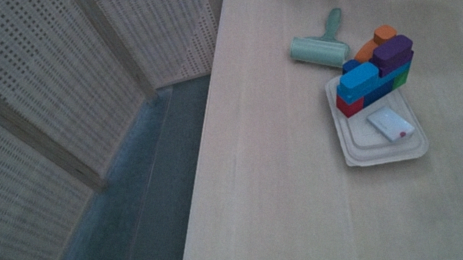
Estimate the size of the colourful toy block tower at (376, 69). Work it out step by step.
Physical size: about 15.6 cm
Edge pixels: (339, 110), (407, 37)
Size in the image = sqrt((407 - 339)^2 + (110 - 37)^2) = 100 px
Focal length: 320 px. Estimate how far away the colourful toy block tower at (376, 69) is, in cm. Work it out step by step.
Depth = focal length * physical size / size in the image = 320 * 15.6 / 100 = 49.9 cm
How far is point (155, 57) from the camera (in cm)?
156.9
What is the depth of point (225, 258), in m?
0.499
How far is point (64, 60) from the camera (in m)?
1.227
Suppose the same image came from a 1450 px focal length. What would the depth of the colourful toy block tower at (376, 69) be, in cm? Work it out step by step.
Depth = focal length * physical size / size in the image = 1450 * 15.6 / 100 = 226.2 cm
